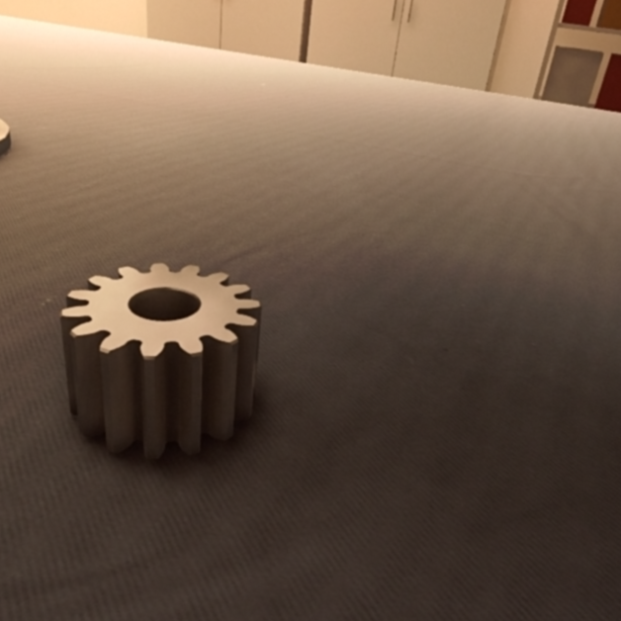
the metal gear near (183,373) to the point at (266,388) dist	3.6cm.
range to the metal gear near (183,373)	11.6cm.
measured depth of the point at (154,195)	26.6cm.
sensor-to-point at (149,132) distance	37.2cm.
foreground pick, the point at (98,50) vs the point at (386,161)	The point at (386,161).
